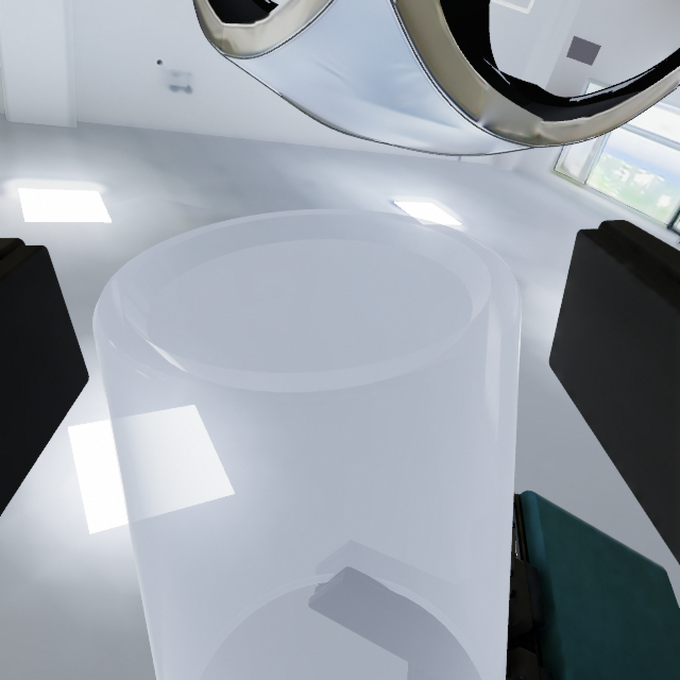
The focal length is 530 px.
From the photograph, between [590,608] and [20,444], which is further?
[590,608]

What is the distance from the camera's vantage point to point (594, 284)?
6.7 centimetres

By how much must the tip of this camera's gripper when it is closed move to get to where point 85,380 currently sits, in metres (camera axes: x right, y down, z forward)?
(-0.036, 0.011, 0.003)

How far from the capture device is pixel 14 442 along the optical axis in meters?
0.062

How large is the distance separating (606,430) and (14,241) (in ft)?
0.262

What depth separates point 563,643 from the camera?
188 mm

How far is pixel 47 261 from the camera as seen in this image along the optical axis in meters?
0.071

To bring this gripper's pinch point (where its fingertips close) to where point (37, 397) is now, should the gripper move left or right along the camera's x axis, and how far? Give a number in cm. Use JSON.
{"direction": "left", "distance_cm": 3.5}

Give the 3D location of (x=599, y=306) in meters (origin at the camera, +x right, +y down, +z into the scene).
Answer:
(0.033, -0.004, 0.066)

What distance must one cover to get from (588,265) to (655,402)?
2.1cm

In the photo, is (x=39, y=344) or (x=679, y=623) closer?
(x=39, y=344)

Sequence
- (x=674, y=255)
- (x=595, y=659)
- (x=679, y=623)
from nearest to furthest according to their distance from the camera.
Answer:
(x=674, y=255), (x=595, y=659), (x=679, y=623)

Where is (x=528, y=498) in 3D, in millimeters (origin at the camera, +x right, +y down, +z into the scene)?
(87, 73, 241)

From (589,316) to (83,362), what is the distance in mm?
73

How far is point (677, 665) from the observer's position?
214 millimetres

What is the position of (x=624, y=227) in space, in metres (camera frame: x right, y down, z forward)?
(0.037, -0.015, 0.069)

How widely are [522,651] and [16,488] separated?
182 mm

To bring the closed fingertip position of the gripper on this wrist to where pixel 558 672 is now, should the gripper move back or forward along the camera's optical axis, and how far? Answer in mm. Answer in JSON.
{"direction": "forward", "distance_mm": 106}

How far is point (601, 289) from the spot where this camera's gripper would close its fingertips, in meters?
0.038

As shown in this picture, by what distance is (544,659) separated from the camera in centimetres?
19.0

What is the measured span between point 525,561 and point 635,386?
180 millimetres

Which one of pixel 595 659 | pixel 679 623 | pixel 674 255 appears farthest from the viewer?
pixel 679 623

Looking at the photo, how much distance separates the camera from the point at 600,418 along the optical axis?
0.219 ft

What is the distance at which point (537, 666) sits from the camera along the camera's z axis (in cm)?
18.1

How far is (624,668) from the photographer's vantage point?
19.6 cm

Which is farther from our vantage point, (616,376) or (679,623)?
(679,623)
